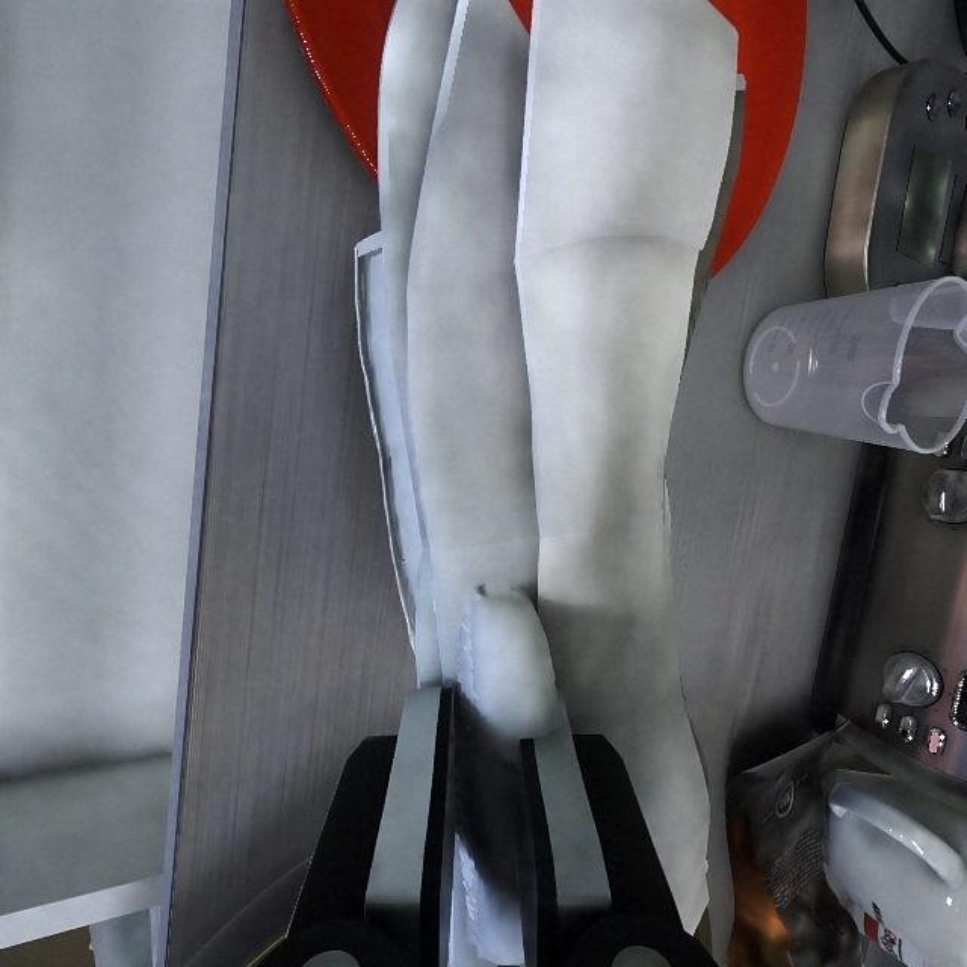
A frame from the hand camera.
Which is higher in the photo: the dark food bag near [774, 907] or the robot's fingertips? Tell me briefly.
The robot's fingertips are higher in the photo.

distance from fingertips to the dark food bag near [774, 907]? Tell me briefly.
450 millimeters away.

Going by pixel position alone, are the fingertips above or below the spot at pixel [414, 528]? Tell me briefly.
The fingertips appear below the spot at pixel [414, 528] in the shot.

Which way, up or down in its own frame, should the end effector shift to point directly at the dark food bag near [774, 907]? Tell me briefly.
The gripper should go down.

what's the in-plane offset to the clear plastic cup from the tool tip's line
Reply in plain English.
176 millimeters to the right and 58 millimeters up to line up with the clear plastic cup.

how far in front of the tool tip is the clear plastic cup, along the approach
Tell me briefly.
The clear plastic cup is 203 millimeters ahead.

